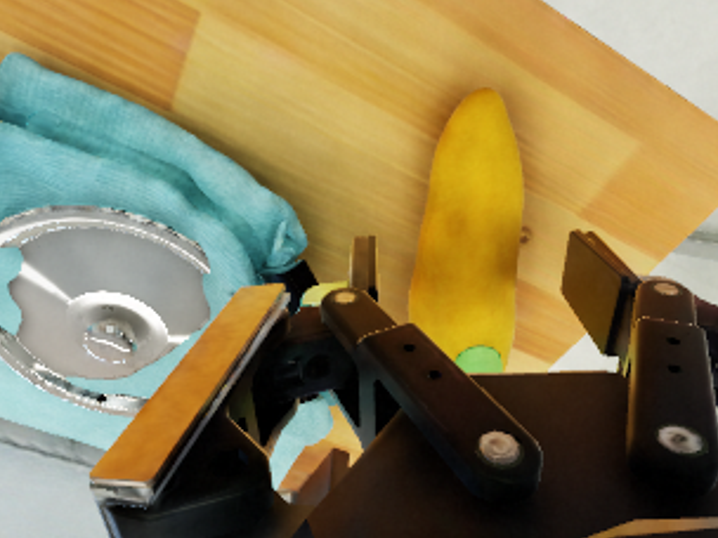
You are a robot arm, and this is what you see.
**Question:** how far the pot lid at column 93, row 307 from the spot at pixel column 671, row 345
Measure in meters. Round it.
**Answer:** 0.18 m

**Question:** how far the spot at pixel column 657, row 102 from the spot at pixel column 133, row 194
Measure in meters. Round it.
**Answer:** 0.16 m

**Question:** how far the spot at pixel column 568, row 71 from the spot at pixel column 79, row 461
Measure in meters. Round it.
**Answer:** 0.25 m

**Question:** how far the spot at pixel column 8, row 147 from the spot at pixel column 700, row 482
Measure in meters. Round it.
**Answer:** 0.18 m

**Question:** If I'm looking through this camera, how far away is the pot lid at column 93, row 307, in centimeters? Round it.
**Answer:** 19 cm

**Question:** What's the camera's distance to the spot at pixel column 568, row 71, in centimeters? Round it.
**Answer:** 16 cm

